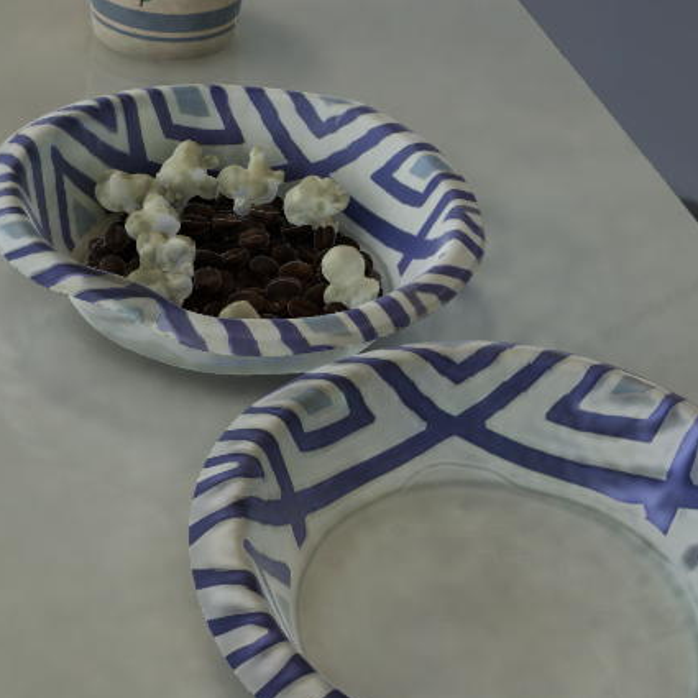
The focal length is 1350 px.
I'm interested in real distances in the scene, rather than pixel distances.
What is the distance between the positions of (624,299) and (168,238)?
153mm

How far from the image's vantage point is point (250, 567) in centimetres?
28.6

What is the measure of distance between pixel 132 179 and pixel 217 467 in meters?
0.150

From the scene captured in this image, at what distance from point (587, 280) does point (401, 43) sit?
184mm

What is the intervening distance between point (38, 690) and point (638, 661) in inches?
5.53

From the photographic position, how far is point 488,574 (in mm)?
341

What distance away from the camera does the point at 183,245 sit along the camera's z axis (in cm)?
41.0

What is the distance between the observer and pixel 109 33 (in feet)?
1.812

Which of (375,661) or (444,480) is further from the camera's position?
(444,480)

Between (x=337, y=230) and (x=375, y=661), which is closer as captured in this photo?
(x=375, y=661)

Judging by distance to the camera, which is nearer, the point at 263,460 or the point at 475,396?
the point at 263,460

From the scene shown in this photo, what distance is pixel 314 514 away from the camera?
1.101 feet

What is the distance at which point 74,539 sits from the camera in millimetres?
337

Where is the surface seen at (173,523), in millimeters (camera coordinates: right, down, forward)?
(-45, 44, 345)

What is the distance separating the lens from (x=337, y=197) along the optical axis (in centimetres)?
44.4

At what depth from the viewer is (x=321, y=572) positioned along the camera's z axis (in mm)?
334

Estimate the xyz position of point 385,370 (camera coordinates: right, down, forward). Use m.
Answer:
(0.009, 0.005, 0.347)
